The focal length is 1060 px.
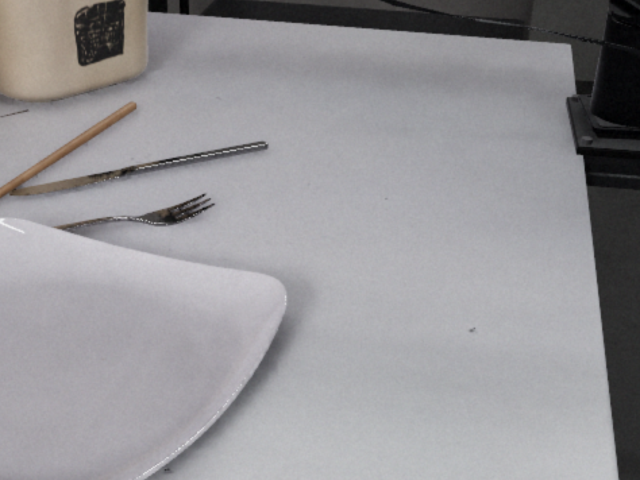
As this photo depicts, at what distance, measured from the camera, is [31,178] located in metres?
0.80

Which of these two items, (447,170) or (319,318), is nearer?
(319,318)

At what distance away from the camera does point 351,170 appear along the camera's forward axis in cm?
82.8

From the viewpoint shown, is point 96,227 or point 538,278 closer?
point 538,278

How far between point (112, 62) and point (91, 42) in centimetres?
3.3

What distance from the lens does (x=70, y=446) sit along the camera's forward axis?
50.4 centimetres

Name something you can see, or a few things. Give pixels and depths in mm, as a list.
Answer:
- metal knife (251, 148): 849 mm
- wooden chopstick (42, 163): 804 mm
- metal fork (157, 217): 738 mm

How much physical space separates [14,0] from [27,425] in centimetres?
47.8

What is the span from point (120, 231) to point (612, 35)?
430mm

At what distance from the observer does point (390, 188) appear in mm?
800

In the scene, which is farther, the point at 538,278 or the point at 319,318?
the point at 538,278

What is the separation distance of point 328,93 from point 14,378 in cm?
50.8

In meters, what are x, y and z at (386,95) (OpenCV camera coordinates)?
(0.062, -0.134, 0.985)

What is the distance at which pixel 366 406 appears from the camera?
0.55 meters

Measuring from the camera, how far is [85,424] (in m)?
0.52

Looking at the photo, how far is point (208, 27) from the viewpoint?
116.2 cm

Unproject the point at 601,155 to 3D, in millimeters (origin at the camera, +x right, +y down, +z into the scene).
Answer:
(228, -68, 868)

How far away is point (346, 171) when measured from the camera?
32.47 inches
